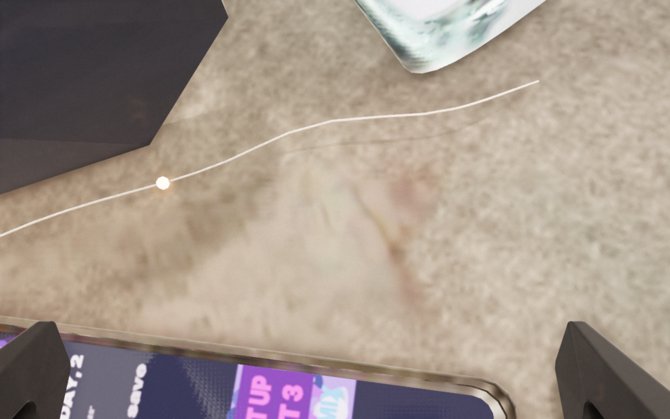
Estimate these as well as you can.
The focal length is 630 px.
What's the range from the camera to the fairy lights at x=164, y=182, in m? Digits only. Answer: 0.168
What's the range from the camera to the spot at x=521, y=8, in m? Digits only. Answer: 0.165
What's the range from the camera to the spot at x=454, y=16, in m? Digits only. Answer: 0.154
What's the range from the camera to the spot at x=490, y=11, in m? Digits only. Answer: 0.158
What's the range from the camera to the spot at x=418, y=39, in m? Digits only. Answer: 0.157
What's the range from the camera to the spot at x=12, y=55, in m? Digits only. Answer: 0.132
